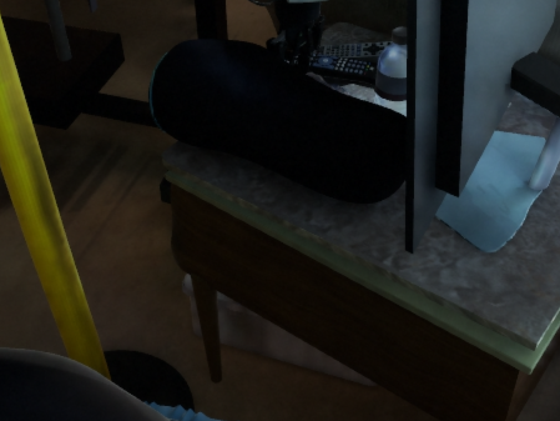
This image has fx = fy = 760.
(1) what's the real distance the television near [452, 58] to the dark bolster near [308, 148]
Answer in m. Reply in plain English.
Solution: Going straight from the television near [452, 58] to the dark bolster near [308, 148] covers 0.25 meters.
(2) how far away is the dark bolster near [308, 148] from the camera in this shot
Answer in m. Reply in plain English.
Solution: Seen from the camera, the dark bolster near [308, 148] lies at a depth of 1.04 meters.
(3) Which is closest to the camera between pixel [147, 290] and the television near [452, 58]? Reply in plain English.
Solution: Comparing pixel [147, 290] and the television near [452, 58], the smaller distance from the camera belongs to the television near [452, 58].
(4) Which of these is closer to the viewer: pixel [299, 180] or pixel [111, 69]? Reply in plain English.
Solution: Out of pixel [299, 180] and pixel [111, 69], closest to the camera is pixel [299, 180].
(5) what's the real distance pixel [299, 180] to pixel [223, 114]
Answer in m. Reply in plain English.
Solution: Between pixel [299, 180] and pixel [223, 114], the distance is 0.14 meters.
